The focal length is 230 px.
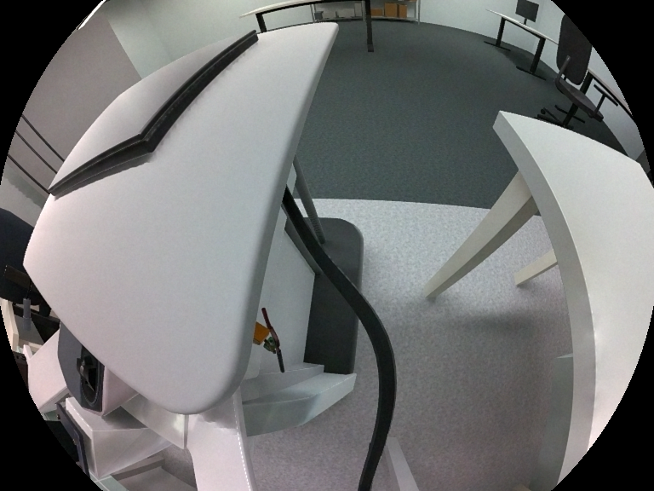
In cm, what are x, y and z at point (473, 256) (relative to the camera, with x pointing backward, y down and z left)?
(-43.9, 2.4, -32.6)

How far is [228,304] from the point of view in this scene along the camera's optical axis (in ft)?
0.21

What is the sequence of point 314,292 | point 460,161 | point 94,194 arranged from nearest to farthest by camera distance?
1. point 94,194
2. point 314,292
3. point 460,161

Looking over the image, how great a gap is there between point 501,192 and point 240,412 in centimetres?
138.0

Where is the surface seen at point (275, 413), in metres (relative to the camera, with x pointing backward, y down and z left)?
(-0.265, 0.245, 0.075)

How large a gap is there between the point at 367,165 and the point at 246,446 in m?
1.19

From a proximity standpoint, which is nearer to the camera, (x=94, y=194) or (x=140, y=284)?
(x=140, y=284)

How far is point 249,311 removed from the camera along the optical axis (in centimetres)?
6.6

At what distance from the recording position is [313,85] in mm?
121

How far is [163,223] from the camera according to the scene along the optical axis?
0.271 ft

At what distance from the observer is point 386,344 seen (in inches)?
2.60

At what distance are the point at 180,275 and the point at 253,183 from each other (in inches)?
1.73

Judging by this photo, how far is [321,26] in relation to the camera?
0.20 meters

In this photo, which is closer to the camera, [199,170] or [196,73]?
[199,170]

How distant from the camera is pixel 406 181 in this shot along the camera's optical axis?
1.06 metres

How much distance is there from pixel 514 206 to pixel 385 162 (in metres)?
0.93

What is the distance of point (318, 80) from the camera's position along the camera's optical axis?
131 mm

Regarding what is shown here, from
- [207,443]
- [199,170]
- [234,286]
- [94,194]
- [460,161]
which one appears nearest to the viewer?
[234,286]

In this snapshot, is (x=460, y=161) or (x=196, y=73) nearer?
(x=196, y=73)

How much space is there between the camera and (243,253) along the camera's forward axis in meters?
0.07

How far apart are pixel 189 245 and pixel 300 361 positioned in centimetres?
57.9

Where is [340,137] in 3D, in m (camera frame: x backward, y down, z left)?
(-1.258, -0.641, -0.079)

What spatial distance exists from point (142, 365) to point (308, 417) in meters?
0.37
